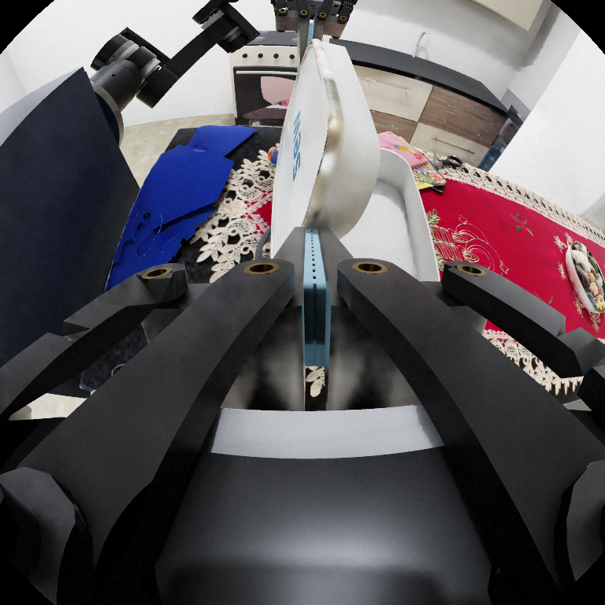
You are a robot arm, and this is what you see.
> depth check: the spot at pixel 187,385 beyond the white bowl at 572,268? Answer yes or no.
No
> What depth does the camera see the blue fabric at 199,183 at? Use m. A rough figure will do.
About 0.28 meters
> How far is the white bowl at 572,268 from the blue fabric at 199,183? Use m. A rough figure will do.
About 0.58 meters
> Between the spot at pixel 410,557 and the spot at pixel 89,94, how much farther out is the latter? Use m. A rough figure will do.
About 0.15 meters
> Which one is closer to the lens, the spot at pixel 207,153 or the spot at pixel 350,139, in this image?
The spot at pixel 350,139
> Where along the depth axis is the spot at pixel 233,232, counting from the camera? Use m. A rough figure will do.
About 0.27 meters
> Is the spot at pixel 284,105 more than 4 meters from where the picture was taken? Answer yes or no.
No
